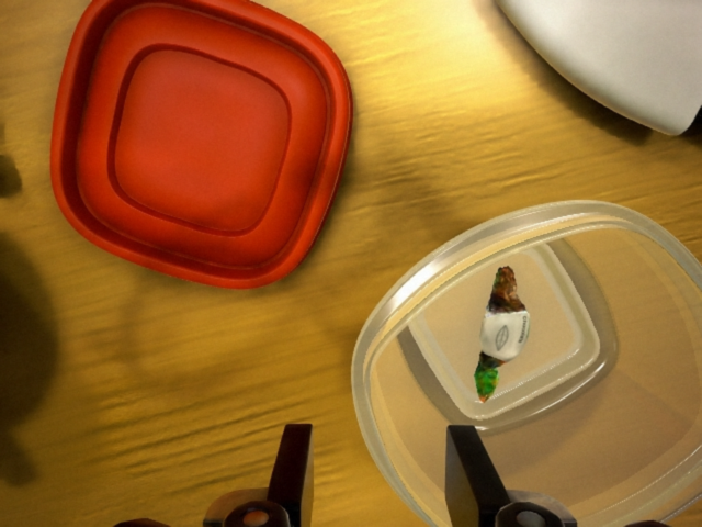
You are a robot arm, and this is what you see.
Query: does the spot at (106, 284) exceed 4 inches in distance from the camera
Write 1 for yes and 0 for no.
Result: 1
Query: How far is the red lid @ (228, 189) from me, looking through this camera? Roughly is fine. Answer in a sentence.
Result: The depth is 9 inches.
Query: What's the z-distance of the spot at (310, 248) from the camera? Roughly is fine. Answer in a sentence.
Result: The depth is 9 inches.
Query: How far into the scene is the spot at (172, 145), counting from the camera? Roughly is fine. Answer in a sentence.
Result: The camera is 9 inches from the spot at (172, 145).
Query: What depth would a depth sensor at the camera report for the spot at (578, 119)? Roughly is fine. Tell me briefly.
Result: Estimated at 9 inches.
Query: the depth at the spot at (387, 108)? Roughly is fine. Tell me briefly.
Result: 9 inches.
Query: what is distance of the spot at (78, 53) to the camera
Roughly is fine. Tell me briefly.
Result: Close to 8 inches.
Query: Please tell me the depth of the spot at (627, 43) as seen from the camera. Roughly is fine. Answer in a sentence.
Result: The camera is 7 inches from the spot at (627, 43).
